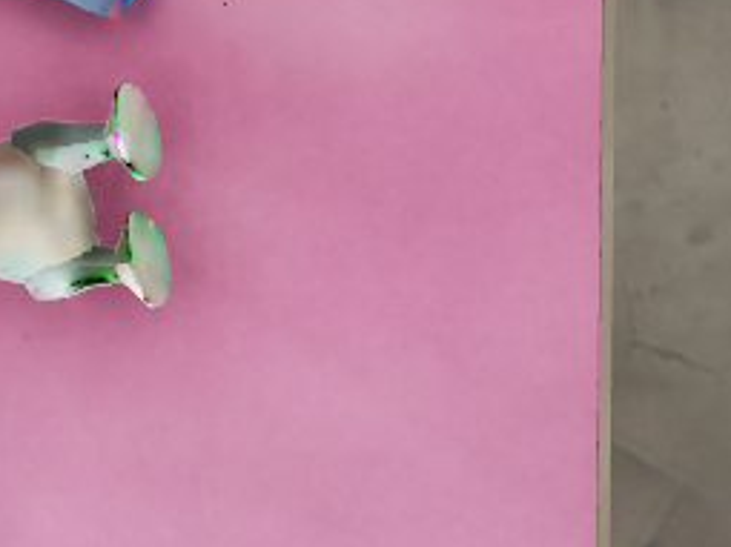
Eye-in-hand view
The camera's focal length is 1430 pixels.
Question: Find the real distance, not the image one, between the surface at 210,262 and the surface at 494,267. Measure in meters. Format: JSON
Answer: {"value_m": 0.043}

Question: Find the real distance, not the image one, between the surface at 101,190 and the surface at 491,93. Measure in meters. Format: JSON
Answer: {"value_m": 0.062}

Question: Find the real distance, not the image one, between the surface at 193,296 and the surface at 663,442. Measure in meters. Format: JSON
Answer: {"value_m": 0.759}

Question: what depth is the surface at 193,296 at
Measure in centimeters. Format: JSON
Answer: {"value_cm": 21.6}

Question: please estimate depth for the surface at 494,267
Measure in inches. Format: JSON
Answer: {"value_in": 8.0}

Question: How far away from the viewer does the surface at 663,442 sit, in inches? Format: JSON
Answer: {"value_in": 36.8}

